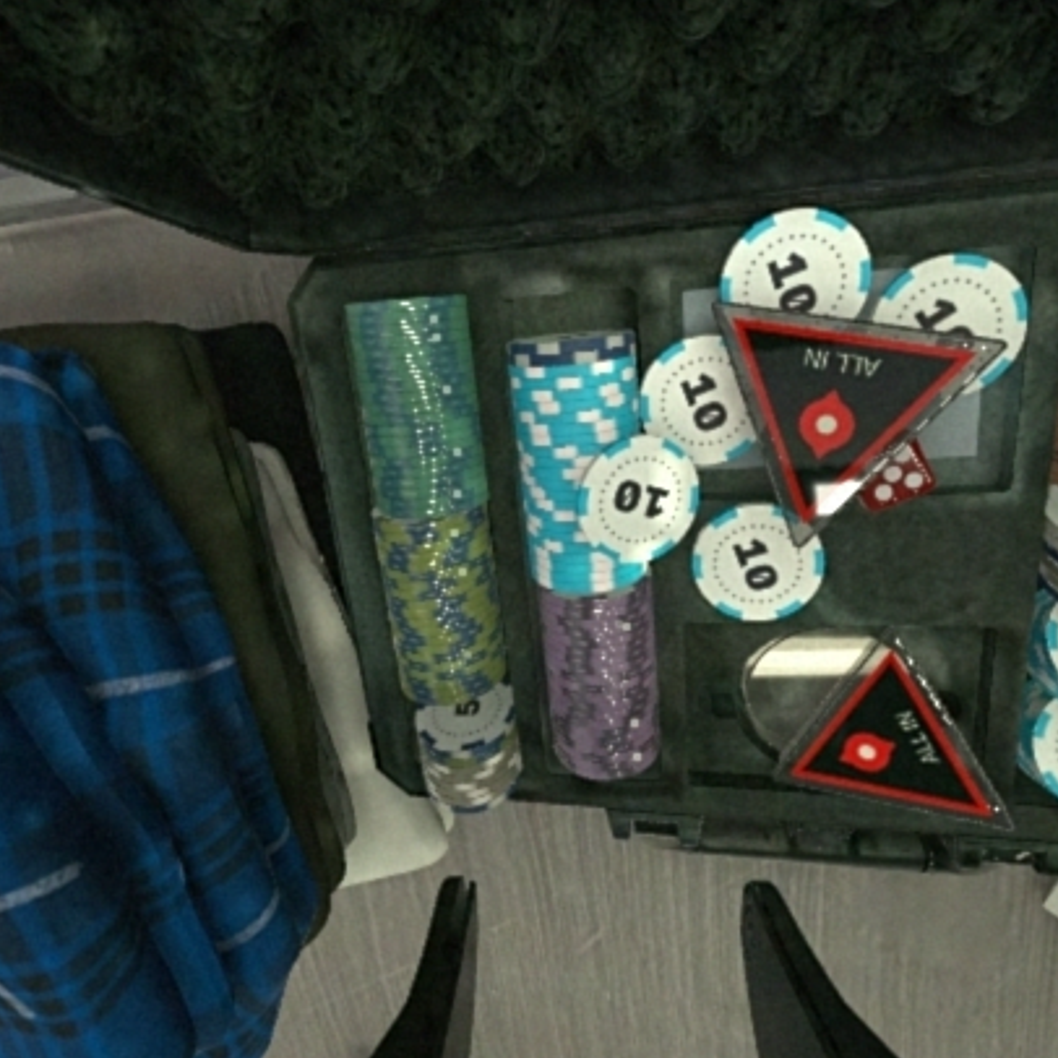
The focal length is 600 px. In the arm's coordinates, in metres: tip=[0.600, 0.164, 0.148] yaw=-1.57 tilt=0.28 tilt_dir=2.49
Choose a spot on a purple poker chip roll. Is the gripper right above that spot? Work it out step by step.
Purple poker chip roll: pixel (611, 725)
Spot straight below the gripper: (623, 698)
Offset right in the picture ≈ -0.004 m
Offset up in the picture ≈ -0.010 m
Picture right, in the arm's axes = (cos(yaw), sin(yaw)) = (cos(-1.57), sin(-1.57)) = (0.001, -1.000)
Picture up, in the arm's axes = (-sin(yaw), cos(yaw)) = (1.000, 0.001)
Move = offset right · picture right + offset up · picture up = -0.004 · (0.001, -1.000) + (-0.010) · (1.000, 0.001) = (-0.010, 0.004) m
Target = tip + move = (0.600, 0.164) + (-0.010, 0.004) = (0.590, 0.168) m
Length of the move = √((-0.010)² + 0.004²) = 0.011 m
Lined up (within 0.02 m)? 0.011 < 0.02, so yes
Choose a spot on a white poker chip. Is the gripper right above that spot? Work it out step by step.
White poker chip: pixel (762, 553)
Spot straight below the gripper: (623, 698)
Offset right in the picture ≈ 0.040 m
Offset up in the picture ≈ 0.048 m
Picture right, in the arm's axes = (cos(yaw), sin(yaw)) = (cos(-1.57), sin(-1.57)) = (0.001, -1.000)
Picture up, in the arm's axes = (-sin(yaw), cos(yaw)) = (1.000, 0.001)
Move = offset right · picture right + offset up · picture up = 0.040 · (0.001, -1.000) + 0.048 · (1.000, 0.001) = (0.048, -0.040) m
Target = tip + move = (0.600, 0.164) + (0.048, -0.040) = (0.648, 0.124) m
Length of the move = √(0.048² + (-0.040)²) = 0.062 m
Lined up (within 0.02 m)? 0.062 ≥ 0.02, so no
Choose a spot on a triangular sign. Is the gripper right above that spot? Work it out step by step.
Triangular sign: pixel (861, 373)
Spot straight below the gripper: (623, 698)
Offset right in the picture ≈ 0.057 m
Offset up in the picture ≈ 0.107 m
Picture right, in the arm's axes = (cos(yaw), sin(yaw)) = (cos(-1.57), sin(-1.57)) = (0.001, -1.000)
Picture up, in the arm's axes = (-sin(yaw), cos(yaw)) = (1.000, 0.001)
Move = offset right · picture right + offset up · picture up = 0.057 · (0.001, -1.000) + 0.107 · (1.000, 0.001) = (0.107, -0.057) m
Target = tip + move = (0.600, 0.164) + (0.107, -0.057) = (0.707, 0.107) m
Length of the move = √(0.107² + (-0.057)²) = 0.121 m
Lined up (within 0.02 m)? 0.121 ≥ 0.02, so no
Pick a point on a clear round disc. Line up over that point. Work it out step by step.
Clear round disc: pixel (801, 684)
Spot straight below the gripper: (623, 698)
Offset right in the picture ≈ 0.061 m
Offset up in the picture ≈ -0.007 m (measured in the arm's xy plane; from this camera angle, the point appears above the landing spot)
Picture right, in the arm's axes = (cos(yaw), sin(yaw)) = (cos(-1.57), sin(-1.57)) = (0.001, -1.000)
Picture up, in the arm's axes = (-sin(yaw), cos(yaw)) = (1.000, 0.001)
Move = offset right · picture right + offset up · picture up = 0.061 · (0.001, -1.000) + (-0.007) · (1.000, 0.001) = (-0.007, -0.061) m
Target = tip + move = (0.600, 0.164) + (-0.007, -0.061) = (0.593, 0.103) m
Length of the move = √((-0.007)² + (-0.061)²) = 0.061 m
Already lined up (within 0.02 m)? 0.061 ≥ 0.02, so no
